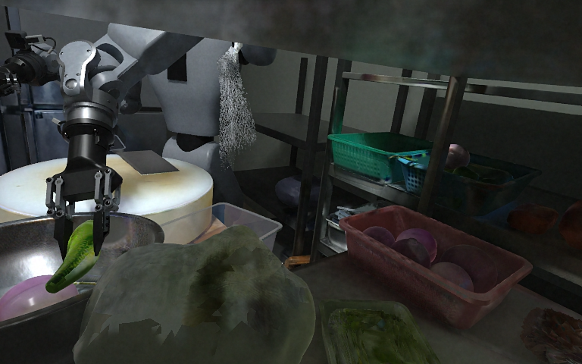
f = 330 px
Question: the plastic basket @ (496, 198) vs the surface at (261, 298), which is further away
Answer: The plastic basket @ (496, 198)

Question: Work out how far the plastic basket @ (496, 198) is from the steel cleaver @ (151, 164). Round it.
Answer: Around 83 cm

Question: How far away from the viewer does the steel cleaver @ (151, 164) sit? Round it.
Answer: Around 84 cm

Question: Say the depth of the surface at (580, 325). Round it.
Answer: Around 47 cm

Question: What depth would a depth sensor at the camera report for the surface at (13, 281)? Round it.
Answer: Around 49 cm

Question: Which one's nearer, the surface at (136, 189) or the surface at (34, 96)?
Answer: The surface at (136, 189)

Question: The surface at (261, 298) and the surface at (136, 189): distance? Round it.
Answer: Around 49 cm

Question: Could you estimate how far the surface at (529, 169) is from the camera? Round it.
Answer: Around 93 cm

